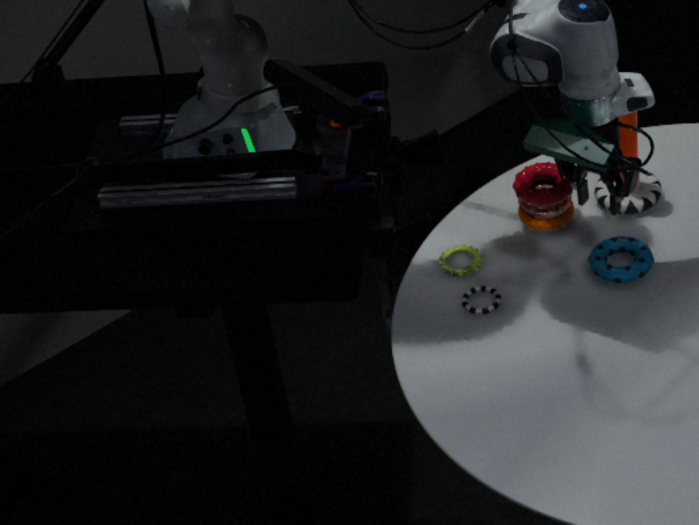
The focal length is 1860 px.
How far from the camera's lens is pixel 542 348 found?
8.923 ft

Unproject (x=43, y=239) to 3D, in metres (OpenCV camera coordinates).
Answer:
(-0.505, -0.038, 3.077)

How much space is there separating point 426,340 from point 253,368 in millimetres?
706

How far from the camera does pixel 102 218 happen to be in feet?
10.082

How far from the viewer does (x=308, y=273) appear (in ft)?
9.566

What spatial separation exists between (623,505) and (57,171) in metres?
1.244

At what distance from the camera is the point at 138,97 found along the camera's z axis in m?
3.356

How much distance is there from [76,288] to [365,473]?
1269mm

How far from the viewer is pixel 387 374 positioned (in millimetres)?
4297

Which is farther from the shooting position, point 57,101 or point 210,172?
point 57,101

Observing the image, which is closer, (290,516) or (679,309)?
(679,309)

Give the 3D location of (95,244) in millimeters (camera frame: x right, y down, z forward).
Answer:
(-416, -29, 3047)

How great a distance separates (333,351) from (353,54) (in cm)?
77.5

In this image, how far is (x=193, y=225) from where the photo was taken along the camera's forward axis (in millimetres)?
3030

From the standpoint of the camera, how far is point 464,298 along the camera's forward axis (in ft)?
9.226

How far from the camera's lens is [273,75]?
2398 millimetres

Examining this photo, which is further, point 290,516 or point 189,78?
point 290,516
